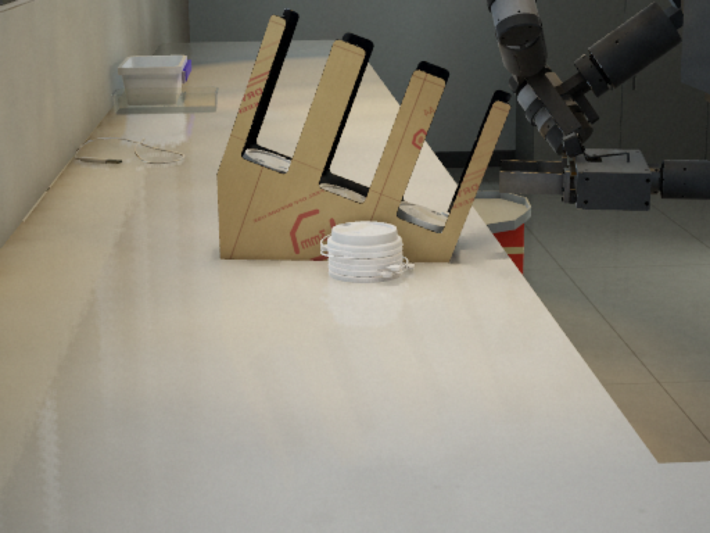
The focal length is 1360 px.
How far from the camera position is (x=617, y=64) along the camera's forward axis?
2.007 metres

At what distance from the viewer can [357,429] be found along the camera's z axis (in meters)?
1.152

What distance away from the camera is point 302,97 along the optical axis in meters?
3.228

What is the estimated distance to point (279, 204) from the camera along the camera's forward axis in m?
1.697

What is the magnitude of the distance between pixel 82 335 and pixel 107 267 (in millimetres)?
284

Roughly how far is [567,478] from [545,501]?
0.048 metres

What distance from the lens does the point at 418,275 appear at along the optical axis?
163.7 cm

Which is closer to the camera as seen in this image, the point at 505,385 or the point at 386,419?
the point at 386,419

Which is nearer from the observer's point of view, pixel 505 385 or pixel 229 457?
pixel 229 457

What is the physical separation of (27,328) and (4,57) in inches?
21.93

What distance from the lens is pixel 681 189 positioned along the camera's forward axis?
1.600m

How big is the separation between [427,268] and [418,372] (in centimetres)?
39.0

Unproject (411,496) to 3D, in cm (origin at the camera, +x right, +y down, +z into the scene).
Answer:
(4.2, 17.1, 101.9)

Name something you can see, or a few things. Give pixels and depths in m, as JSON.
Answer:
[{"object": "clear tub", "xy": [161, 97], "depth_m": 2.984}]

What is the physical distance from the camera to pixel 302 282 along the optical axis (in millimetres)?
1613

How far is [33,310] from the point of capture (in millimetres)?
1514

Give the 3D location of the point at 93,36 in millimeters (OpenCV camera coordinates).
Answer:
(-540, -474, 2818)

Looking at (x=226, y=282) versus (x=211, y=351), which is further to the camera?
(x=226, y=282)
